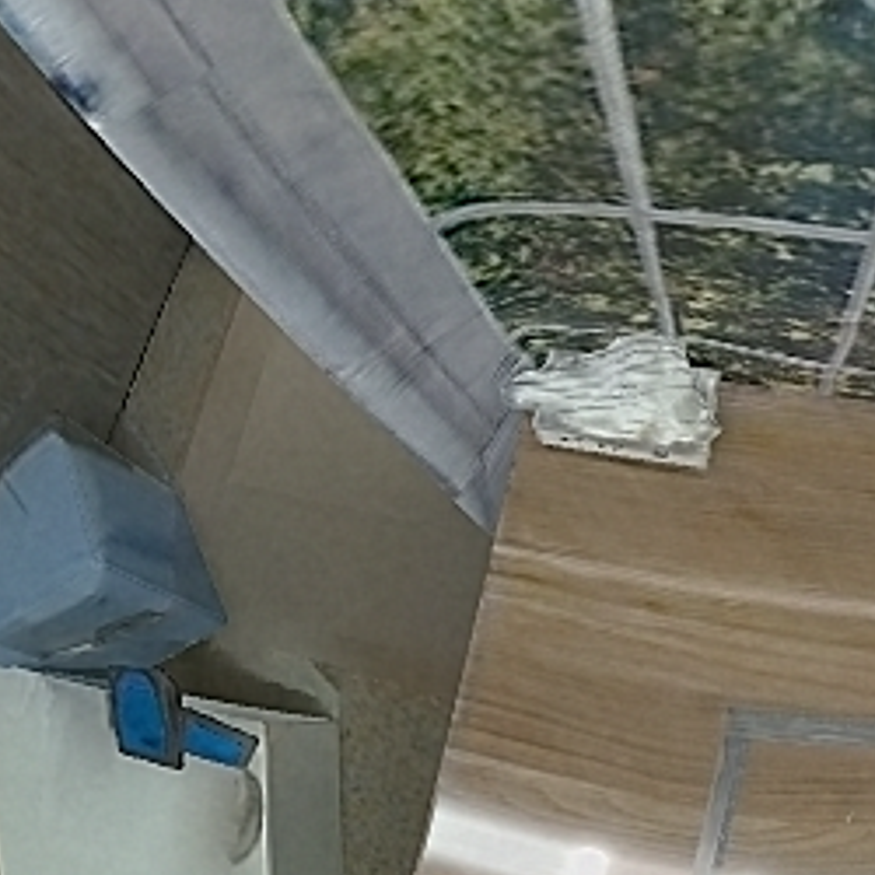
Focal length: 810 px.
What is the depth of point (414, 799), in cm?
131.9
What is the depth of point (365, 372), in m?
0.518
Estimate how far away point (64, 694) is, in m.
1.187
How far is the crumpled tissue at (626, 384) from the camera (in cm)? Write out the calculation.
Actual size ≈ 14.4 cm
Opposite edges: (515, 378), (696, 388)
Apparent size = √((696 - 515)² + (388 - 378)²) = 181 px
Distance = focal length · actual size / apparent size = 810 · 14.4 / 181 = 64.4 cm
